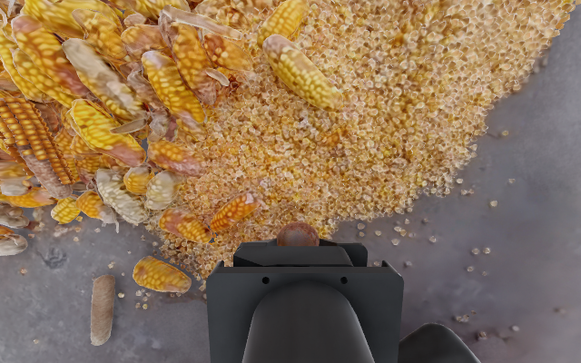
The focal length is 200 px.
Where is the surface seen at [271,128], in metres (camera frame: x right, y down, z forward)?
(-0.023, -0.067, 0.253)

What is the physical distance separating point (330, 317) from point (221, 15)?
288 millimetres

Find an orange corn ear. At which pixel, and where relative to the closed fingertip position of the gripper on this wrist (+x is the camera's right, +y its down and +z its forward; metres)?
(221, 218), offset (-0.097, -0.017, 0.056)

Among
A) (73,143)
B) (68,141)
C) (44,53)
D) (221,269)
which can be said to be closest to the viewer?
(221,269)

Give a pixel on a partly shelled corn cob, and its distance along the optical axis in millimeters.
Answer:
[47, 161], 231 millimeters

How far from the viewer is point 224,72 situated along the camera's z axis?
0.249 metres

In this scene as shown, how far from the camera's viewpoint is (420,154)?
0.845ft

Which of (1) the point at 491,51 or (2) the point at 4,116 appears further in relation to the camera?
(1) the point at 491,51

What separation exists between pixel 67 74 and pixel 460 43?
0.409m

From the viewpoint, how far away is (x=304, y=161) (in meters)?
0.268

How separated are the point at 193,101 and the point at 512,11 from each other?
0.372 meters

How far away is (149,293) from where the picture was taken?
315mm

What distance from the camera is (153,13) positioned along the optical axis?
20.8 cm

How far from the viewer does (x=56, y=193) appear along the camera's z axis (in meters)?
0.242

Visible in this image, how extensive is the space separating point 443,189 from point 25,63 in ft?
1.630

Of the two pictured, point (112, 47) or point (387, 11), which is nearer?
point (112, 47)

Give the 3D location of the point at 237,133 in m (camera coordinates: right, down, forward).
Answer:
(-0.069, -0.062, 0.261)

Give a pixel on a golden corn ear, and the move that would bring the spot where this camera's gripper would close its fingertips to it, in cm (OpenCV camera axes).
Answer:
[168,85], offset (-13.4, -16.4, 0.1)

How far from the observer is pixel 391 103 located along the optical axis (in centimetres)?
24.6

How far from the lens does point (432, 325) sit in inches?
9.48

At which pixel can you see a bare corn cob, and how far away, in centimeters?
(102, 300), 29.5 centimeters
